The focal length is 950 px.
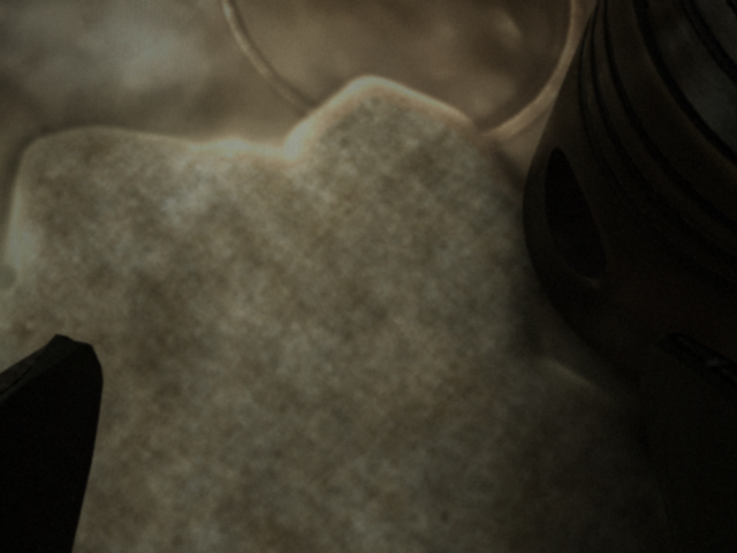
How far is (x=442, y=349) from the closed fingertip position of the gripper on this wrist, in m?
0.137

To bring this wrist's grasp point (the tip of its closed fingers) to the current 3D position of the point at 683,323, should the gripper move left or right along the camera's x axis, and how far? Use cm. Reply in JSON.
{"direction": "right", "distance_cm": 7.6}

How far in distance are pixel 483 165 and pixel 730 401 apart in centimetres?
19.1

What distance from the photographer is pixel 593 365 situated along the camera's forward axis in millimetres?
277

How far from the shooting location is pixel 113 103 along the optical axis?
0.303 m

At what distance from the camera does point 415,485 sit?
0.266 m

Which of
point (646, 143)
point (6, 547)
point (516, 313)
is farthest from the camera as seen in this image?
point (516, 313)

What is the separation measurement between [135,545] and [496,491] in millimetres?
102

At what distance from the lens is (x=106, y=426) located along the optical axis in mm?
270

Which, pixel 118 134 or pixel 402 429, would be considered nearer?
pixel 402 429

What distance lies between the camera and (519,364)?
0.909 ft

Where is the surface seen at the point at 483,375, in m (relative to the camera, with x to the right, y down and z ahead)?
(0.033, 0.029, 0.276)

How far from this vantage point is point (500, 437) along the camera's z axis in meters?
0.270

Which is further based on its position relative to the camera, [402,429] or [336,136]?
[336,136]

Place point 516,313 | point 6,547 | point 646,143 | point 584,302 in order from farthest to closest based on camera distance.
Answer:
point 516,313 → point 584,302 → point 646,143 → point 6,547

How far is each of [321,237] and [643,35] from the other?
5.36 inches

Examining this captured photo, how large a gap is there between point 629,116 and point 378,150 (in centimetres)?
12.0

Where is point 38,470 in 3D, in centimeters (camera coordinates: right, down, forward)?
(-4.4, 2.6, 12.4)

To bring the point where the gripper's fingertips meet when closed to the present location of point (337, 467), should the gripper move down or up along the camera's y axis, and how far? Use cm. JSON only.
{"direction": "down", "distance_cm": 4.6}

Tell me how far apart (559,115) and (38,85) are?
16.9 centimetres

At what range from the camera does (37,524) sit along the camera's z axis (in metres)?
0.124

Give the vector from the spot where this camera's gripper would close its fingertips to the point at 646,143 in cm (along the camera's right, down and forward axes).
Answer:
(5.5, -3.4, 4.3)

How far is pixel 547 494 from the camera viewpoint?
266mm

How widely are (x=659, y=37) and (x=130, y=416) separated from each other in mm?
178

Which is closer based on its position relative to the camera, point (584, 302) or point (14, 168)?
point (584, 302)

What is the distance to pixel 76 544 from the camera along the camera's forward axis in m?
0.260

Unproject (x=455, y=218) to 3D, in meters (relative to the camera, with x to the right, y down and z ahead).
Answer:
(0.027, -0.018, 0.291)
